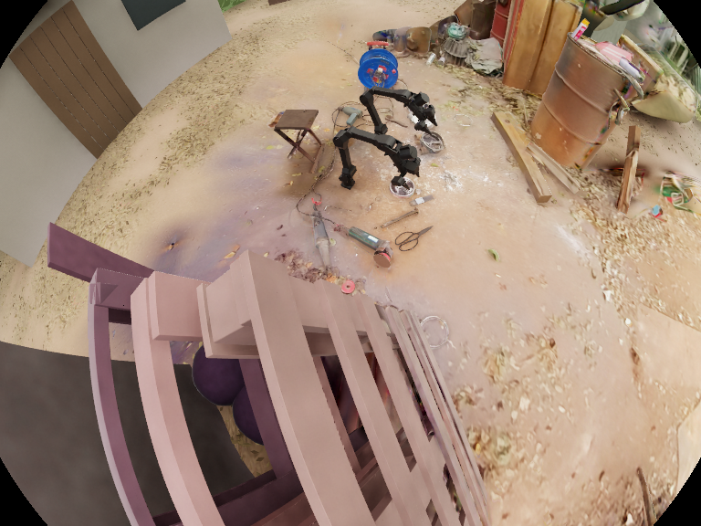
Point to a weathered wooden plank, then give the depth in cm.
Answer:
(572, 187), 141.3 cm

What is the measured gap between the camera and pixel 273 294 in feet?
1.271

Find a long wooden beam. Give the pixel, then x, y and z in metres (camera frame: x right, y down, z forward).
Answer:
[528,166], at (1.159, -0.626, 1.460)

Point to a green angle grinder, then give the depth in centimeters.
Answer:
[383,254], 131.0 centimeters

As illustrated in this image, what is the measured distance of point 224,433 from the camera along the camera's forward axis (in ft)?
3.487

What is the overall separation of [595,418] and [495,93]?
8.366 feet

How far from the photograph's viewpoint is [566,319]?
45.69 inches

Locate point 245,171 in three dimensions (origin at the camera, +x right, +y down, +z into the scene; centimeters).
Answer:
(-72.3, -63.4, 174.6)

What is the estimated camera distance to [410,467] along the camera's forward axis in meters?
0.505

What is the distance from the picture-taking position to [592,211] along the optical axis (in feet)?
4.539

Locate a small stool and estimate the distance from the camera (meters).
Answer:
(299, 119), 1.429 meters

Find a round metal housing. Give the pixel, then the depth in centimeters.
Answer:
[430,142], 163.0 centimeters

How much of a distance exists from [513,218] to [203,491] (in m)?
1.759

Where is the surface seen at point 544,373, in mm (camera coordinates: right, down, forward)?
(977, 559, 1074)

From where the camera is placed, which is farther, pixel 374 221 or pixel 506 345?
pixel 374 221

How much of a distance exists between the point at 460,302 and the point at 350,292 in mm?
547

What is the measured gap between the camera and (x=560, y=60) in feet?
3.512

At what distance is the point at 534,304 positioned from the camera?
3.994 feet

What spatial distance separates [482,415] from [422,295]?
0.665 m

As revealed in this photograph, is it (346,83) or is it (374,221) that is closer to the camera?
(374,221)

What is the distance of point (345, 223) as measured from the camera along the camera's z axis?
4.929 feet

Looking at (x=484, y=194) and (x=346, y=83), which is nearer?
(x=484, y=194)
